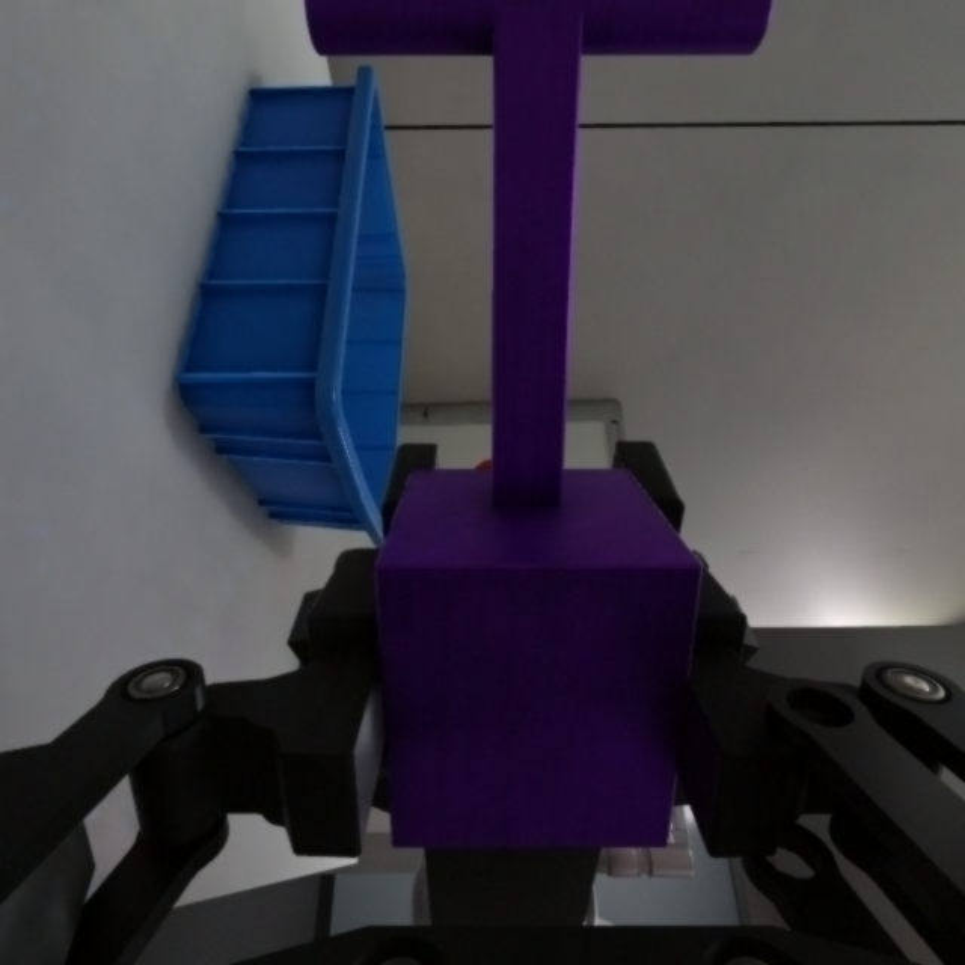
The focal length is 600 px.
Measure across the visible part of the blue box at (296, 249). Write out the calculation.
True size ≈ 25.4 cm
Opposite edges: (279, 523), (307, 86)
Size in pixels = √((307 - 279)² + (523 - 86)²) = 438 px
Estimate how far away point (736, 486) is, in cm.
121.9
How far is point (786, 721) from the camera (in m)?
0.05
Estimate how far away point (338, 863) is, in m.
0.56
